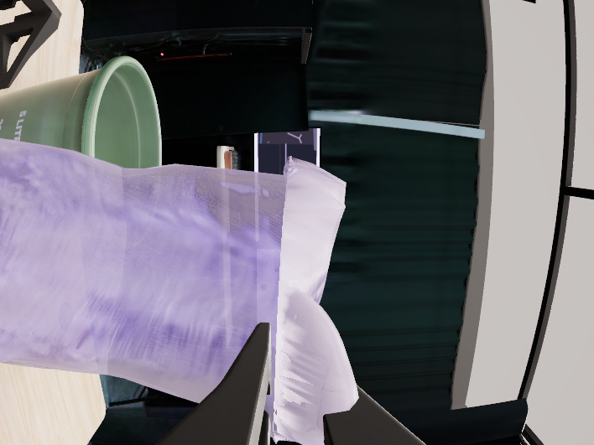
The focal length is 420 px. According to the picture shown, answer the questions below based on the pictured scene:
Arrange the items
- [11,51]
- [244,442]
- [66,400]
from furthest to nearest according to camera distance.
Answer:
1. [66,400]
2. [11,51]
3. [244,442]

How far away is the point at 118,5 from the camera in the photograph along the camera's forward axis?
158.0 cm

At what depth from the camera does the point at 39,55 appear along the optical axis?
501 millimetres

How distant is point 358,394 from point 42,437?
0.644 metres

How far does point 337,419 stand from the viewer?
60mm

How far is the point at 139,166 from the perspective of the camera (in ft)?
1.759

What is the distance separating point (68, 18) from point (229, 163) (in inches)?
53.93

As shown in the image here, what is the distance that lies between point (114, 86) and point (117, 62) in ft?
0.339

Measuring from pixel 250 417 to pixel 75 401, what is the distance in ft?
2.377

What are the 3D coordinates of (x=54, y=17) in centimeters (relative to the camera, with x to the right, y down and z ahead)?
(-21.9, -18.6, 29.8)

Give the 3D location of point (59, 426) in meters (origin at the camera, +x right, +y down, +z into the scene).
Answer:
(-0.387, 0.327, 0.542)

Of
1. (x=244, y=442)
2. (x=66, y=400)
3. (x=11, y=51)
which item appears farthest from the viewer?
(x=66, y=400)

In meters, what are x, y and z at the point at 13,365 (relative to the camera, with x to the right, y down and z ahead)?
(-0.384, 0.190, 0.446)

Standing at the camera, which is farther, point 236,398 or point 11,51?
point 11,51

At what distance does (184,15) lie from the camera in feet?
5.250

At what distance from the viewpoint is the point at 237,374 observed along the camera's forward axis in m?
0.075

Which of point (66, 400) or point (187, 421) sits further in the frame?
point (66, 400)

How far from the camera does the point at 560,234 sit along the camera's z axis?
5.255ft

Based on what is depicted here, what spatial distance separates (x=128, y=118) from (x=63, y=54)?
8.72 inches

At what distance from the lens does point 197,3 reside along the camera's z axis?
5.229 feet

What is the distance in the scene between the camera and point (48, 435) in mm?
502

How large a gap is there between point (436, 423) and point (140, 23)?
223.8cm

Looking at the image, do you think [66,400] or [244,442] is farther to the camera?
[66,400]
